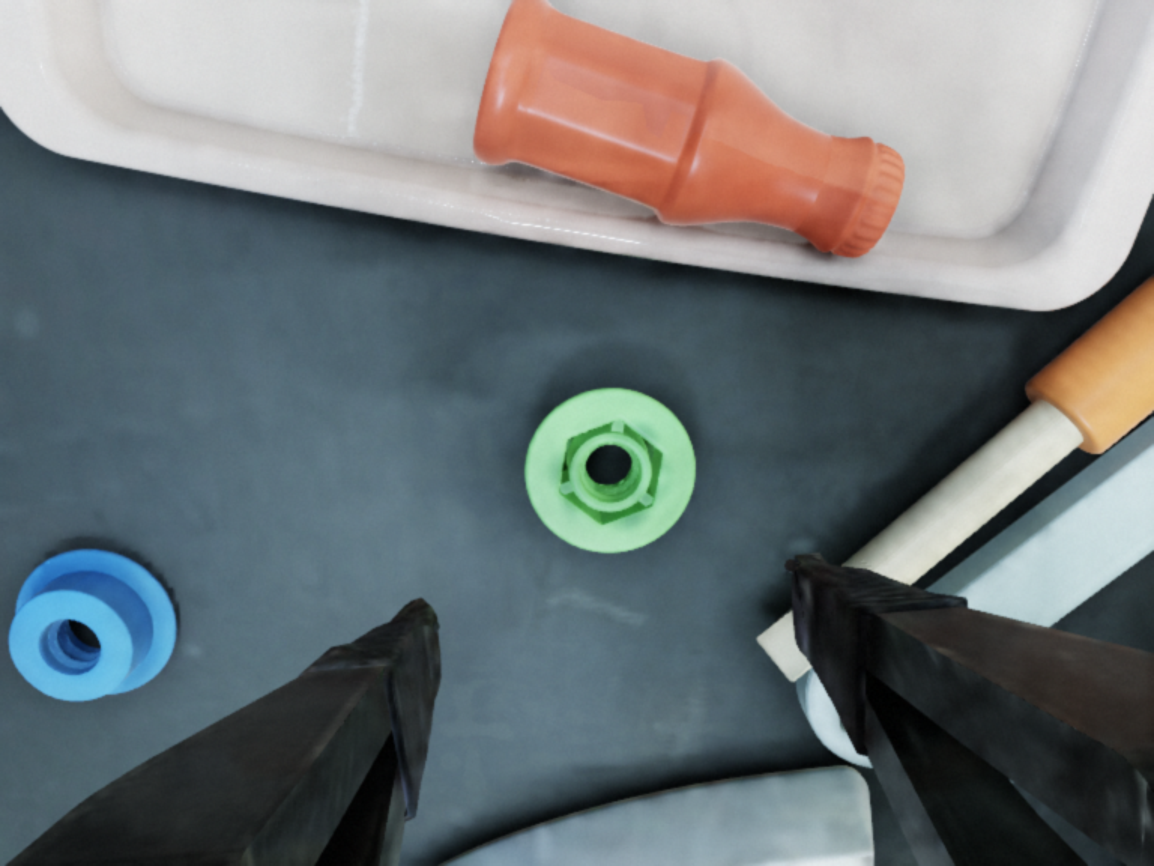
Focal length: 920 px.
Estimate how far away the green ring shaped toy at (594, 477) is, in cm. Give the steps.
Actual size ≈ 3.4 cm
Opposite edges: (534, 508), (686, 431)
Apparent size = √((686 − 534)² + (508 − 431)²) = 170 px
Distance = focal length × actual size / apparent size = 920 × 3.4 / 170 = 18.4 cm
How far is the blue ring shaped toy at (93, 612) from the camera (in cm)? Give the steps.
Actual size ≈ 3.1 cm
Opposite edges: (93, 549), (93, 699)
Apparent size = 699 − 549 = 150 px
Distance = focal length × actual size / apparent size = 920 × 3.1 / 150 = 19.0 cm
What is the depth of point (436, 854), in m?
0.220
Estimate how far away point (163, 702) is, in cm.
20.9
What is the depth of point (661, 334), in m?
0.192
